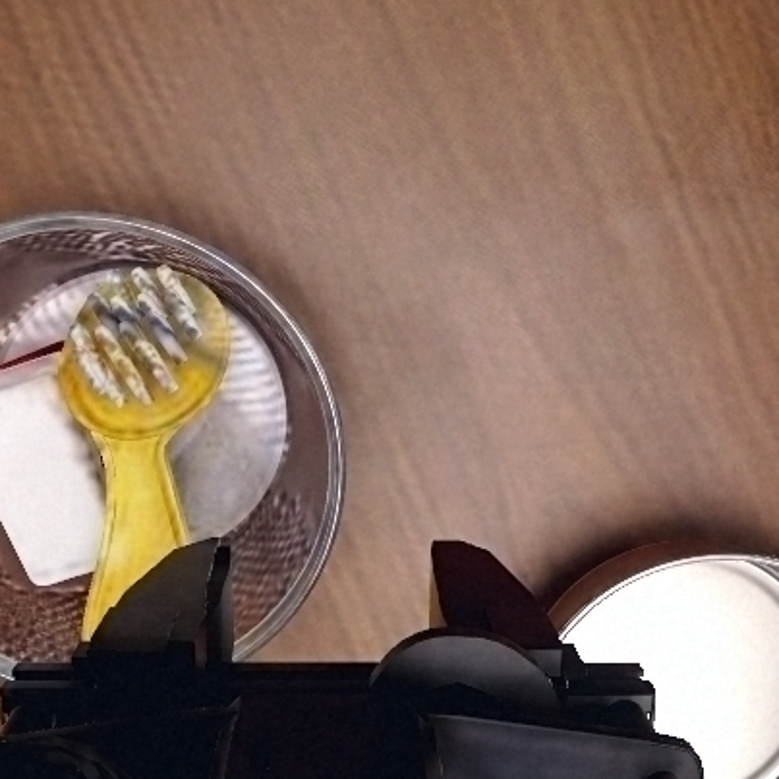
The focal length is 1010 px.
How far forward of the tool tip is the yellow brush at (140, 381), along the tool axis, in cm?
6.0 cm.
In end-effector terms, how much left/right and up/down until the tool tip points at the yellow brush, in cm?
Left: 4.8 cm, up: 3.2 cm.
Determine the lateral and vertical displacement of the end effector required to align it with the surface at (731, 118) in the tool frame. In cm, please.
Right: 10.5 cm, up: 9.8 cm.
At what distance from the camera does the surface at (731, 118) appear, in cm?
26.4 cm.
